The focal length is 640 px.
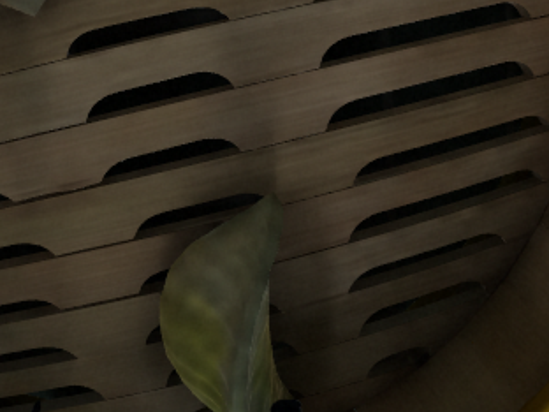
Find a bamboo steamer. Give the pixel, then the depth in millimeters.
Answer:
(528, 314), 150 millimeters

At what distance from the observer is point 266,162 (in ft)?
0.443

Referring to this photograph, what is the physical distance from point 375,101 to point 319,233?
4.2 cm

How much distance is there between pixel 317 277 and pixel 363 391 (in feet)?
0.132

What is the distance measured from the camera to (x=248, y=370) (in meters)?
0.121

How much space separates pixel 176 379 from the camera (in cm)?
15.5

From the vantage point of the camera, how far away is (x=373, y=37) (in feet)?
0.518

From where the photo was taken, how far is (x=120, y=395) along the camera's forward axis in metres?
0.151

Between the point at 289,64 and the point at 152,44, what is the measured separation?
2.8cm

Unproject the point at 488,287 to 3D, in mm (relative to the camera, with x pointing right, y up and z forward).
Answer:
(56, -22, 163)

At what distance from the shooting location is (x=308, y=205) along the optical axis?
5.56 inches

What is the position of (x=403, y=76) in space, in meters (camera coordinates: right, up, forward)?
(0.028, 0.027, 0.135)

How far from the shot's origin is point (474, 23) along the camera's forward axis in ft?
0.533

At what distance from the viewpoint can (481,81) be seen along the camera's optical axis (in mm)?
169
